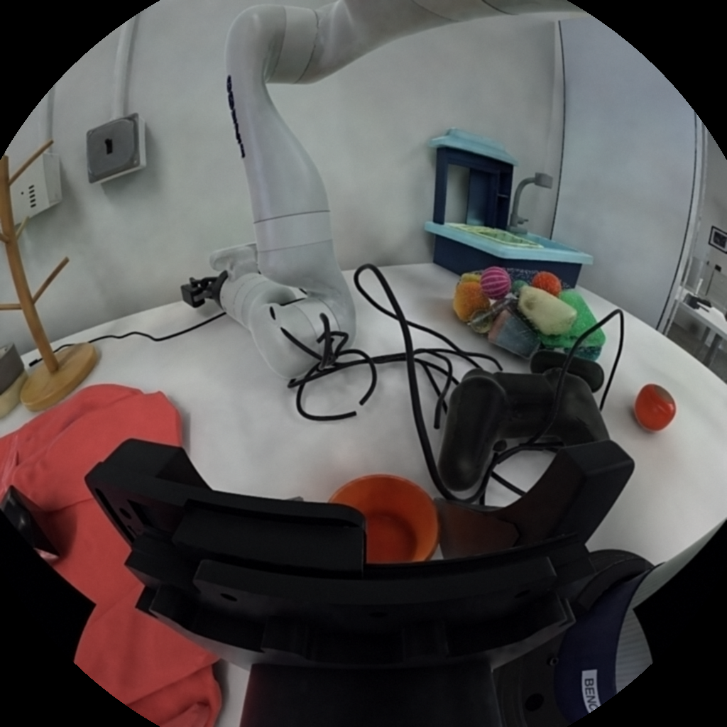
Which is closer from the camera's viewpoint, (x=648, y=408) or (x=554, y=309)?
(x=648, y=408)

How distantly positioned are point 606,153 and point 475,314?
81.1 cm

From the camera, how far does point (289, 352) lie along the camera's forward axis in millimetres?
244

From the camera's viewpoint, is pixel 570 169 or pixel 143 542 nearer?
pixel 143 542

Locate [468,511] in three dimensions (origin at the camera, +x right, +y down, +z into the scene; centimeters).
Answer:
(4.1, 5.7, 9.6)

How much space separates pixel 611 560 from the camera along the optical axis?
0.103 m

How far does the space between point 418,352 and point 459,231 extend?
0.371 meters

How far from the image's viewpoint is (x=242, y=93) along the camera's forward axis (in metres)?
0.142

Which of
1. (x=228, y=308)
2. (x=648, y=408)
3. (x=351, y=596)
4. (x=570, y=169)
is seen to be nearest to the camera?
(x=351, y=596)

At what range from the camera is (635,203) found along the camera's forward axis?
45.1 cm

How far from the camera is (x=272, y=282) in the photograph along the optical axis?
1.054 ft

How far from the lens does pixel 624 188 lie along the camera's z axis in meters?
0.464

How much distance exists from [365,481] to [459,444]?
2.65 inches

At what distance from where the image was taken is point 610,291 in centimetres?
60.8

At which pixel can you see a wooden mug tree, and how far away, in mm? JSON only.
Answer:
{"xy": [81, 356], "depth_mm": 285}

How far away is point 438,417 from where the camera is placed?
17.9 cm

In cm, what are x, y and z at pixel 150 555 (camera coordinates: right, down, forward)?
(-3.6, 3.2, 3.1)

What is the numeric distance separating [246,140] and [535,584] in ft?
0.929
